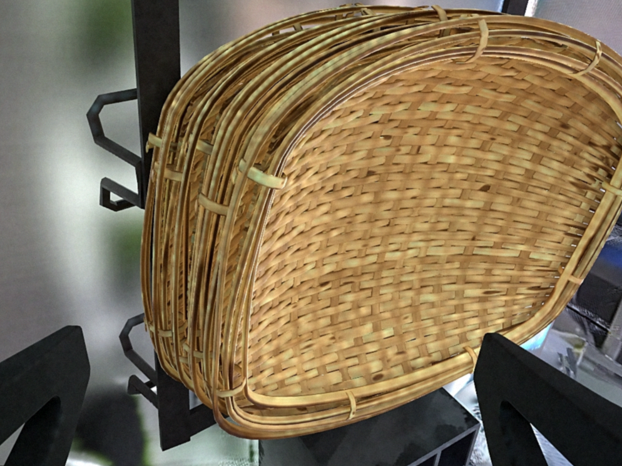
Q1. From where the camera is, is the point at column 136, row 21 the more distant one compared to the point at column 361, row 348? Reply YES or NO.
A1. NO

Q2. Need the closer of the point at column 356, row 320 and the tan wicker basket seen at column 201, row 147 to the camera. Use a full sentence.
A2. For the point at column 356, row 320 versus the tan wicker basket seen at column 201, row 147, closer to the camera is the tan wicker basket seen at column 201, row 147.

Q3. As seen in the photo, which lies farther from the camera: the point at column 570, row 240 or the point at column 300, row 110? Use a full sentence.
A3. Of the point at column 570, row 240 and the point at column 300, row 110, the more remote from the camera is the point at column 570, row 240.

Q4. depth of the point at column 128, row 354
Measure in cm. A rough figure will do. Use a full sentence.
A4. The camera is separated from the point at column 128, row 354 by 24 centimetres.

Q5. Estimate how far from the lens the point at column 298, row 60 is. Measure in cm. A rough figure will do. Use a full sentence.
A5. The distance from the camera to the point at column 298, row 60 is 12 centimetres.

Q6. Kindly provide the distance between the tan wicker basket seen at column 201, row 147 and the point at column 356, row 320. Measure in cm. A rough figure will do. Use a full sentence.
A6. distance from the tan wicker basket seen at column 201, row 147 to the point at column 356, row 320 is roughly 12 centimetres

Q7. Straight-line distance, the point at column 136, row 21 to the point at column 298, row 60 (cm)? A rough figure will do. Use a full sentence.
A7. Going straight from the point at column 136, row 21 to the point at column 298, row 60 covers 6 centimetres.

